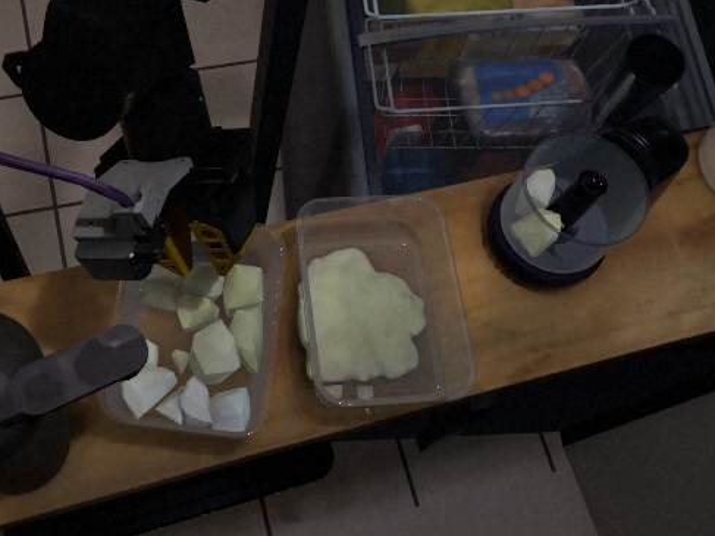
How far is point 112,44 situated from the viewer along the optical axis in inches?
15.46

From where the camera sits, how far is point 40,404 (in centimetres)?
43.6

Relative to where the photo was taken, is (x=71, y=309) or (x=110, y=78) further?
(x=71, y=309)

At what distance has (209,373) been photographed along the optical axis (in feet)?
2.094

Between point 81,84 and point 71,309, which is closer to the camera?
point 81,84

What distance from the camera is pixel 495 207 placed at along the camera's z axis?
74.1cm

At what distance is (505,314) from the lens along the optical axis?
28.79 inches

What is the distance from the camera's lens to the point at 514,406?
4.895 feet

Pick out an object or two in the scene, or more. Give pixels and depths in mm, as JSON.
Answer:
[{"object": "food chopper", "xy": [657, 149], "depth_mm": 692}, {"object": "dark grey container", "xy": [16, 398], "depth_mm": 435}, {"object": "pale faceted chunk", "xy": [213, 369], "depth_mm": 638}]

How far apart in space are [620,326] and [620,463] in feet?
3.320

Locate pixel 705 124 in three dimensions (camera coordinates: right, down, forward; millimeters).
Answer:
(500, -211, 1272)

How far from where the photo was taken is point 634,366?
1.252 m

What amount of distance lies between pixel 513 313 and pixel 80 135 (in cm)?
43.1

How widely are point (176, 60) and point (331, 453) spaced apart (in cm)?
106.5

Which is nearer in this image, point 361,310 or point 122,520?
point 361,310

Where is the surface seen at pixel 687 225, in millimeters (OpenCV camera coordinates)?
(298, -40, 803)

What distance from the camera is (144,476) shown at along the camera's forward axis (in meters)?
0.620

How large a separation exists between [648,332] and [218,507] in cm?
85.9
